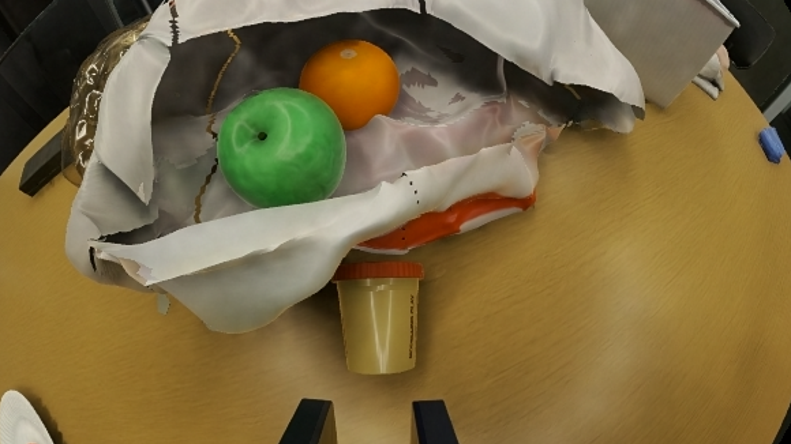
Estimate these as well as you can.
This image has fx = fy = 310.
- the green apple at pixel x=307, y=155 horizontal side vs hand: left
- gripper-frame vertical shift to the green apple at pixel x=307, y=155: 8.5 centimeters up
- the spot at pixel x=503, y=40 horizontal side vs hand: right
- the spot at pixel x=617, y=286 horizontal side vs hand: right
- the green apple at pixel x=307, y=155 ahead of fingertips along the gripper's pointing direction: 9.0 centimeters
